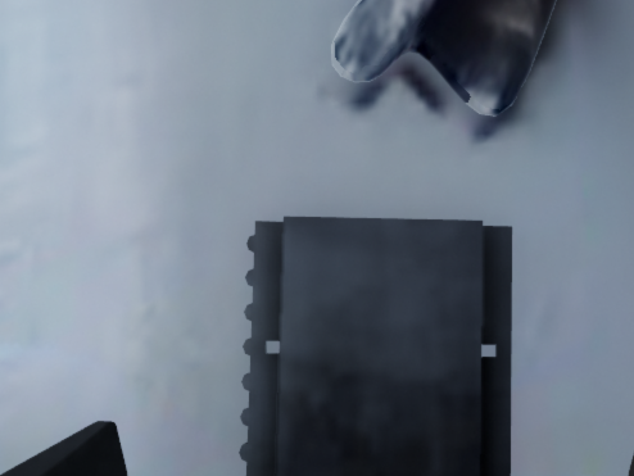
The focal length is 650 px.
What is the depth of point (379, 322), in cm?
16.1
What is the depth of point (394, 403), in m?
0.160
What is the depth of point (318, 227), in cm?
16.3
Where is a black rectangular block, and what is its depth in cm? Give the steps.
Position in the image: (366, 471)
Endpoints: (249, 406), (510, 408)
Size in pixels = √((510 - 249)² + (408 - 406)²) = 261 px
True size ≈ 6.8 cm
Depth = focal length · true size / size in pixels = 650 · 6.8 / 261 = 16.9 cm
